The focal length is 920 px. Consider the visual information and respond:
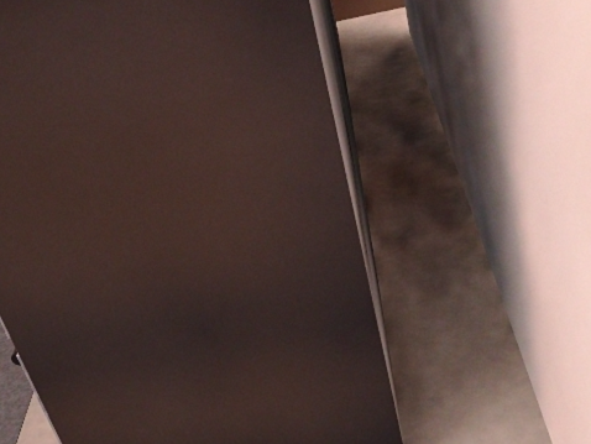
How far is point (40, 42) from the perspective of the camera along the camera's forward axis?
0.56 m

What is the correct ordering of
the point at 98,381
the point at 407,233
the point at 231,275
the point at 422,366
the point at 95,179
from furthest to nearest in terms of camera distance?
the point at 407,233, the point at 422,366, the point at 98,381, the point at 231,275, the point at 95,179

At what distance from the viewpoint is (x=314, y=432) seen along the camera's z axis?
2.407ft

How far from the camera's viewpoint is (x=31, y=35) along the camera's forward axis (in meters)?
0.56

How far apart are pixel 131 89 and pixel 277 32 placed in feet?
0.32

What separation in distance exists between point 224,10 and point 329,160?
120mm

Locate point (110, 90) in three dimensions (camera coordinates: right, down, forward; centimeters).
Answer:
(-11.6, -8.2, 57.8)

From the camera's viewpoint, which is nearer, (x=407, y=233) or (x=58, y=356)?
(x=58, y=356)

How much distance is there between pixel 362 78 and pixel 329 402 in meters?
0.82

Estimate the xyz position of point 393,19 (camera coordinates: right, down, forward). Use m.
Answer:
(0.174, -0.359, 1.637)

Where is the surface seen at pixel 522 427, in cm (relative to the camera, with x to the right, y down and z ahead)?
(19.0, 17.2, 77.3)

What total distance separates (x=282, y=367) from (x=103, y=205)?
0.19 m

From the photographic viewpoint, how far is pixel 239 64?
0.57 meters

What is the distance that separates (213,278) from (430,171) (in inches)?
22.30

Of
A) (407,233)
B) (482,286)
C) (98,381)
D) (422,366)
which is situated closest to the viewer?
(98,381)

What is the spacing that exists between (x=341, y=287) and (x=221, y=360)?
11.1cm

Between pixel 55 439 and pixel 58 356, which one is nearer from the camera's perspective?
pixel 58 356

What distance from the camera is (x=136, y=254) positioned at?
642mm

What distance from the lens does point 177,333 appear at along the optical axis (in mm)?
679

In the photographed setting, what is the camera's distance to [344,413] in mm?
724

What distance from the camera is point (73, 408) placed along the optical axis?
0.72m

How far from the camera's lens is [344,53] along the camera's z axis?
5.087ft

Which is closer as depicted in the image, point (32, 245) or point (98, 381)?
point (32, 245)
